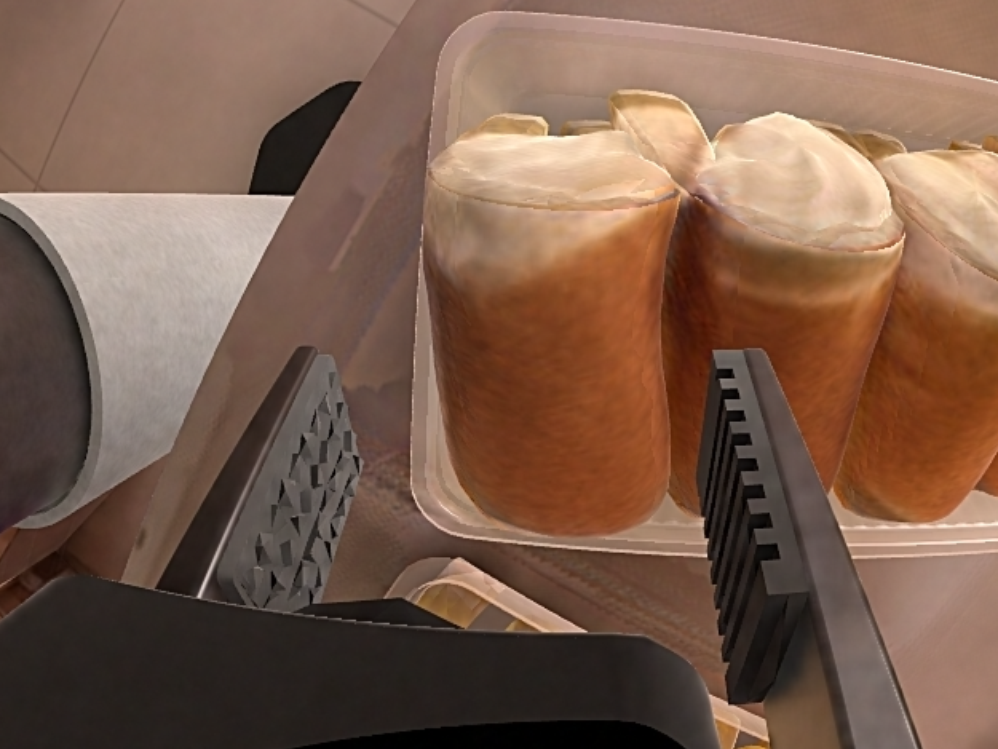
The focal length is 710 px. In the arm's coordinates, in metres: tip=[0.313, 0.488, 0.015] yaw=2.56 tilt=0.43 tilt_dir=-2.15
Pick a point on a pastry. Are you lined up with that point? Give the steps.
Pastry: pixel (510, 318)
Where the gripper would land: (544, 363)
Offset right in the picture: about -0.005 m
Offset up in the picture: about 0.010 m
Picture right, in the arm's axes = (cos(yaw), sin(yaw)) = (cos(2.56), sin(2.56)) = (-0.836, 0.549)
Picture up, in the arm's axes = (-sin(yaw), cos(yaw)) = (-0.549, -0.836)
Move = offset right * picture right + offset up * picture up = -0.005 * (-0.836, 0.549) + 0.010 * (-0.549, -0.836) = (-0.001, -0.011) m
Target = tip + move = (0.313, 0.488) + (-0.001, -0.011) = (0.312, 0.477) m
Length of the move = sqrt((-0.001)^2 + (-0.011)^2) = 0.011 m
Lined up (within 0.02 m)? 0.011 < 0.02, so yes
